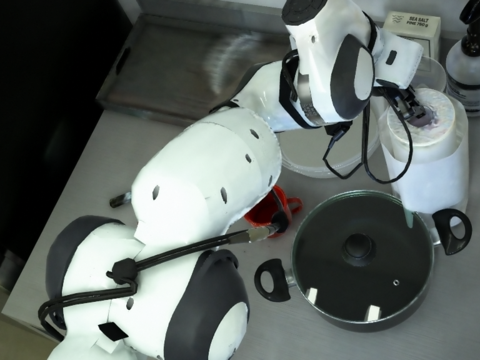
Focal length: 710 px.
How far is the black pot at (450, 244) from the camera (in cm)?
125.0
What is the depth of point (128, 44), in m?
1.72
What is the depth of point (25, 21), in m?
1.48
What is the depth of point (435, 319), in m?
1.26
